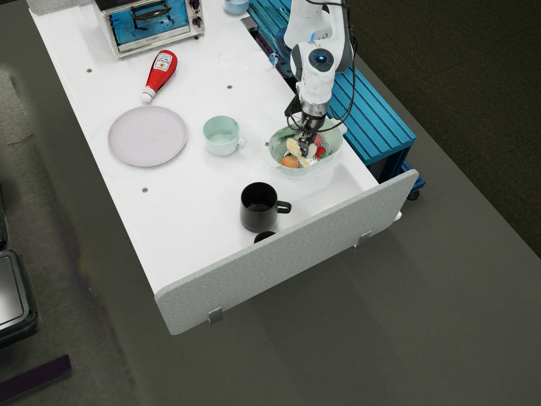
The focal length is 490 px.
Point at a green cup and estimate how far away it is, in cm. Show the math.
Location: (225, 127)
Endpoints: (217, 115), (230, 153)
Size in pixels = sqrt((230 - 217)^2 + (153 - 115)^2) = 40 px
Physical size ≈ 13.7 cm
Distance = focal length * physical size / size in pixels = 490 * 13.7 / 40 = 167.8 cm
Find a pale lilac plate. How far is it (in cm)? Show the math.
Location: (143, 135)
Endpoints: (108, 143), (186, 128)
Size in pixels = sqrt((186 - 108)^2 + (143 - 128)^2) = 79 px
Physical size ≈ 27.4 cm
Distance = focal length * physical size / size in pixels = 490 * 27.4 / 79 = 169.9 cm
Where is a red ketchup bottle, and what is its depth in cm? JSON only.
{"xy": [165, 57], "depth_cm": 180.8}
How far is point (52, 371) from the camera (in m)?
1.811
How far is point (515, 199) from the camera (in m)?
2.344
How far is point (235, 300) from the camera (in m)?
1.372
